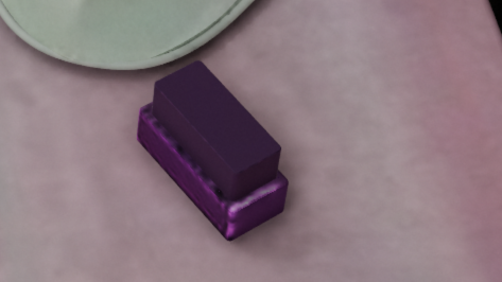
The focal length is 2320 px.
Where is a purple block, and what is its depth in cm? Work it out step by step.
Location: (196, 147)
Edges: (154, 82), (273, 216)
Span in the image = √((273 − 154)² + (216 − 82)²) = 179 px
Actual span ≈ 7.3 cm
Distance = focal length × actual span ÷ span in the image = 2320 × 7.3 ÷ 179 = 94.6 cm
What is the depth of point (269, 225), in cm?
95.3
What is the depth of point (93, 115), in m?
0.98
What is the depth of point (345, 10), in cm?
103.3
